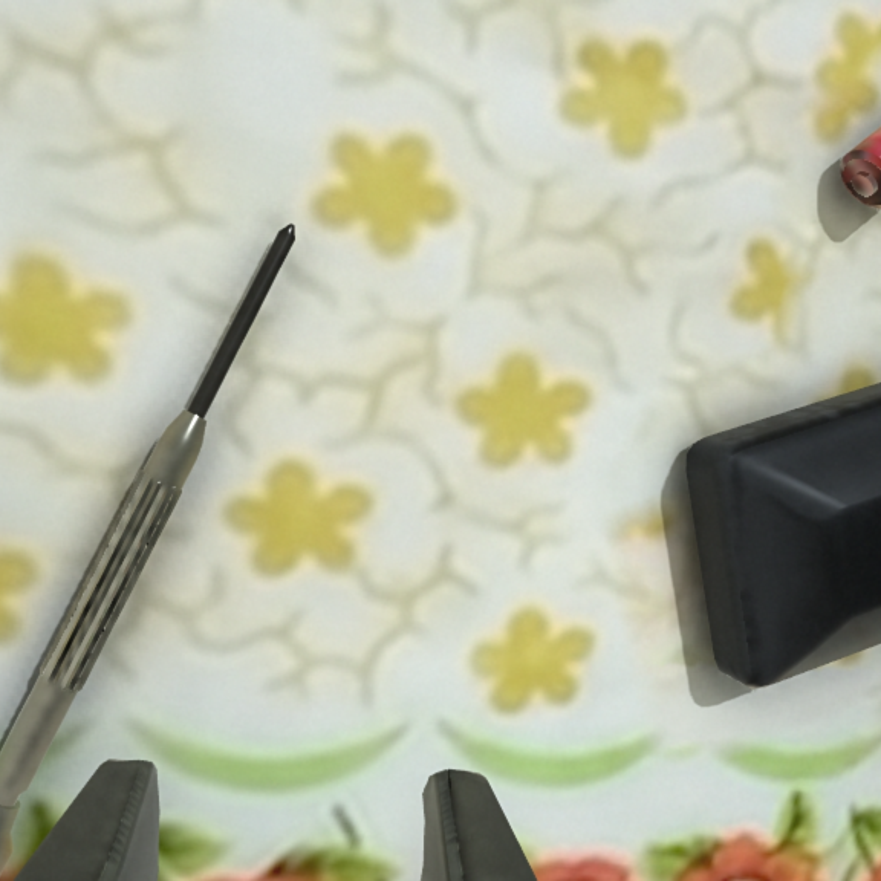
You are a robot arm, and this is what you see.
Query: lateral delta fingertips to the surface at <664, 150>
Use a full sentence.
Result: In the left-right direction, the surface at <664, 150> is displaced from the claw by 4.9 cm right.
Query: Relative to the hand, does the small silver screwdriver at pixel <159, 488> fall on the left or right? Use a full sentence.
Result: Measured against the claw, the small silver screwdriver at pixel <159, 488> lies left.
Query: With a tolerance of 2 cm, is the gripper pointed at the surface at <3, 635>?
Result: No.
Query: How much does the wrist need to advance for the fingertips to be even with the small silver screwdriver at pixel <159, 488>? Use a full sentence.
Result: Looking down the gripper's axis, the fingertips are behind the small silver screwdriver at pixel <159, 488> by 4.1 cm.
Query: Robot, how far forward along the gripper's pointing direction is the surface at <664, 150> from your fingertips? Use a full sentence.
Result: Moving straight along its axis, the tool tip reaches the level of the surface at <664, 150> after 8.6 cm.
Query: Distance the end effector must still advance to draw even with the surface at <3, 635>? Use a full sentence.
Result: For the fingertips to be even with the surface at <3, 635>, the arm must advance 3.3 cm.
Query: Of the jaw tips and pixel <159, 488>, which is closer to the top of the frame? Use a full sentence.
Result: Pixel <159, 488> is nearer the top of the frame than the jaw tips.
